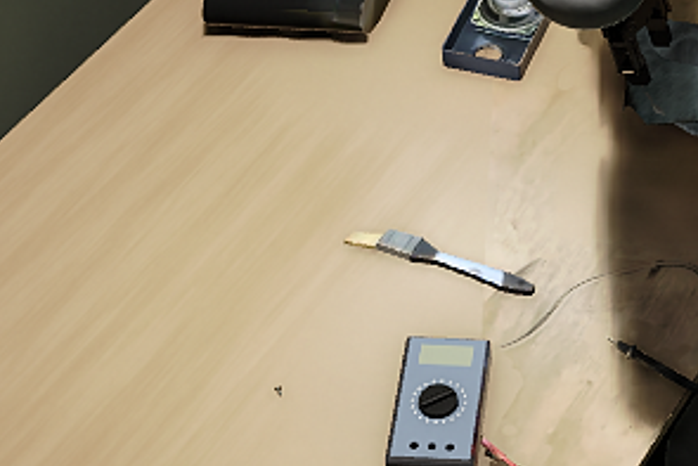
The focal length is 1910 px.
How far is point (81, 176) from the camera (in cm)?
169.3
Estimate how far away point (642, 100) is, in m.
1.739
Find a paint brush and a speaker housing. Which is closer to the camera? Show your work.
Paint brush: pixel (417, 254), depth ≈ 160.9 cm
Speaker housing: pixel (472, 43), depth ≈ 180.0 cm
Compare the depths: 160.9 < 180.0
Closer: paint brush
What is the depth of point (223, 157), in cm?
170.6
